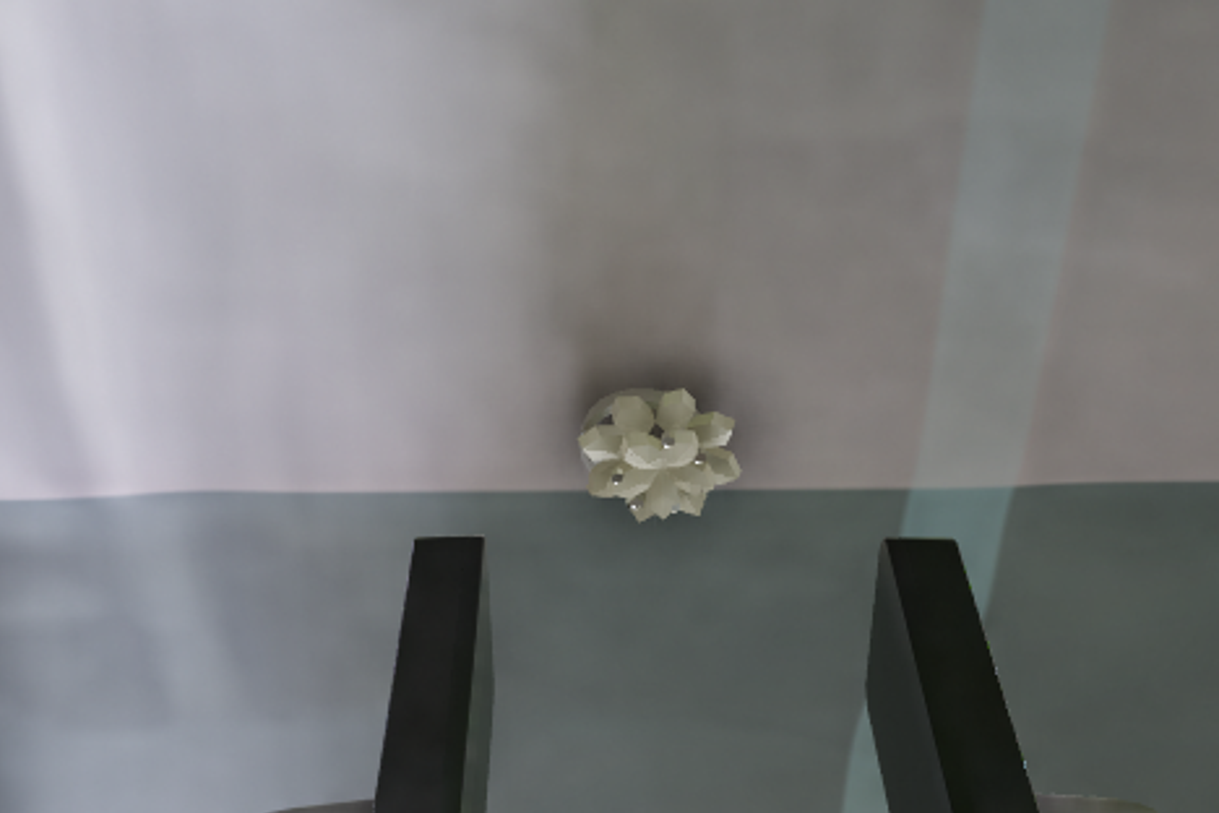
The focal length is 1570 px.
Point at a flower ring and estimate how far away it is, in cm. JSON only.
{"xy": [662, 485], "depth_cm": 19.9}
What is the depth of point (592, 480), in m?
0.202
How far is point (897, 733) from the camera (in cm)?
14.2
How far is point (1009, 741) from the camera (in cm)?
12.6
